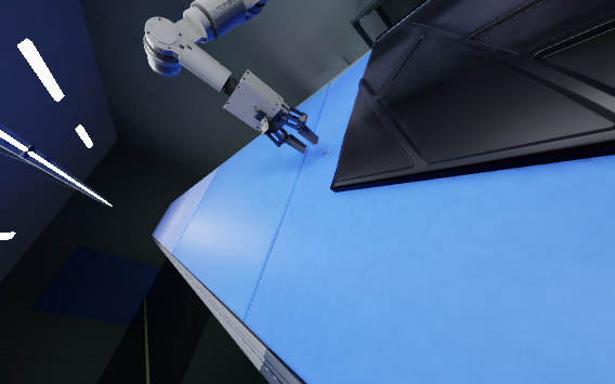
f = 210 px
What's the camera's distance to the point at [506, 162]?
A) 24 centimetres B) 12 centimetres
=> A
What's the camera's distance to the point at [549, 18]?
A) 12 centimetres B) 6 centimetres C) 25 centimetres
=> C
What's the camera's distance to the point at [267, 107]?
A) 194 centimetres B) 93 centimetres C) 44 centimetres
=> C
